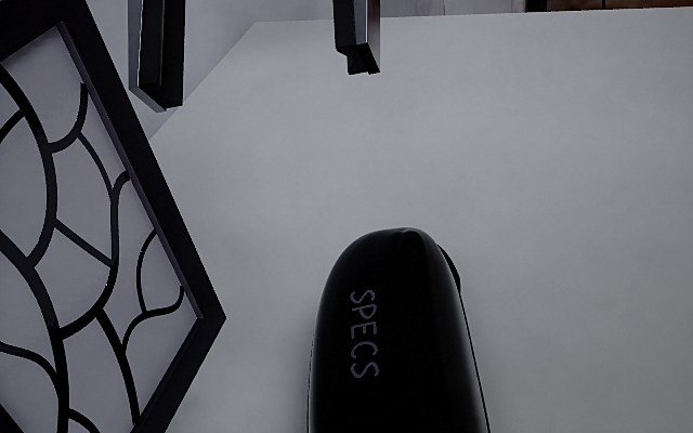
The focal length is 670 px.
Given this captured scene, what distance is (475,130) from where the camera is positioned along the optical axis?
0.494 metres

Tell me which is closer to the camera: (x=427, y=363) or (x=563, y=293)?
(x=427, y=363)

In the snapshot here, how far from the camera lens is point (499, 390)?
311 millimetres

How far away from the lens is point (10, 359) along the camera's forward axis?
19.0cm

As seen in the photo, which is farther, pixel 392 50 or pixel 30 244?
pixel 392 50

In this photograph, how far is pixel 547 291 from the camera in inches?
14.00

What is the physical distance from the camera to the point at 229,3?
67.8cm

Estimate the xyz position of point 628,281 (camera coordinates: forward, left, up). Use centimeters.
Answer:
(35.3, -14.9, -3.5)

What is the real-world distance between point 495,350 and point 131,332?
0.177 meters

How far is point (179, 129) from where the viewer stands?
56.2 centimetres

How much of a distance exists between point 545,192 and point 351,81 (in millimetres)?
228

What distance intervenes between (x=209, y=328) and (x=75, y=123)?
10.8cm

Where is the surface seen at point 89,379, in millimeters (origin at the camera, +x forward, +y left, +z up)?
(220, 85, -54)

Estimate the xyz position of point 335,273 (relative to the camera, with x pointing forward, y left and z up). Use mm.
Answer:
(324, 5, -28)

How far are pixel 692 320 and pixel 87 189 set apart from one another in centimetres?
28.2

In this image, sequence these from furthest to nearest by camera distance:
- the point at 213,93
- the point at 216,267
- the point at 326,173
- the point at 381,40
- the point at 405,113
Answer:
the point at 381,40
the point at 213,93
the point at 405,113
the point at 326,173
the point at 216,267

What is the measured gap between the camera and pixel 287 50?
26.07 inches

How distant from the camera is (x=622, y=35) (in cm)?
58.5

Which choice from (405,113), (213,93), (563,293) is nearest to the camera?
(563,293)

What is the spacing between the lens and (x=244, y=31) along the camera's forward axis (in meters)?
0.714

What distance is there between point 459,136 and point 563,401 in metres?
0.236

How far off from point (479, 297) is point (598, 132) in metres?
0.183

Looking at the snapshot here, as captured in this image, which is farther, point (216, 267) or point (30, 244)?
point (216, 267)
